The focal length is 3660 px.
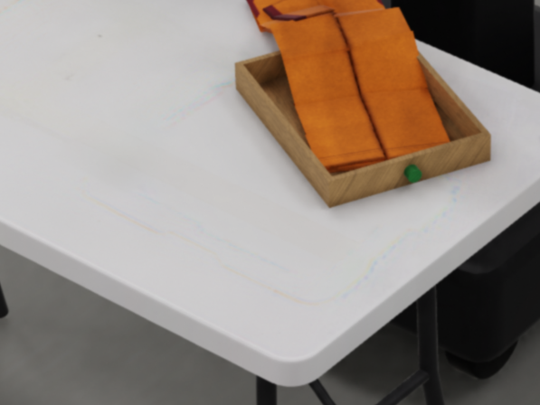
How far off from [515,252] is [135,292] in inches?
38.08

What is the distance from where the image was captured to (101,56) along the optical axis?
459.5 cm

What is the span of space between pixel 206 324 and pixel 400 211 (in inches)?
11.99

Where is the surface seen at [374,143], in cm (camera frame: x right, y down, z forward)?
(12.6, -7.1, 440.6)

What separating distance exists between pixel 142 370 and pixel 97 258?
103.5cm

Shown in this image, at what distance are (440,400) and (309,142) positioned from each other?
0.451 meters

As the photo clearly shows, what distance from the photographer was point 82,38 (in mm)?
4628

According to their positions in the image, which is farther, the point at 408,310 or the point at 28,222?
the point at 408,310

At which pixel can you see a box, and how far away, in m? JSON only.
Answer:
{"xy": [275, 111], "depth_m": 4.420}

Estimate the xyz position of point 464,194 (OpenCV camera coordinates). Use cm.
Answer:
(23.1, -0.9, 434.0)

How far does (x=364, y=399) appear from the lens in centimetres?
521.4

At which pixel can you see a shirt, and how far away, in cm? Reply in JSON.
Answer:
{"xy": [364, 114], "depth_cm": 445.5}

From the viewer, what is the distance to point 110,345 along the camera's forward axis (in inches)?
209.84

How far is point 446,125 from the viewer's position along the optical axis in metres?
4.447

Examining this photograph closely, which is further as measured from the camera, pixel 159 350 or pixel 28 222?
pixel 159 350

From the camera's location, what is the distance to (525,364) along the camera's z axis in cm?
526.5

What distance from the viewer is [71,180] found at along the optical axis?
4387mm

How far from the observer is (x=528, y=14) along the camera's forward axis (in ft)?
17.229
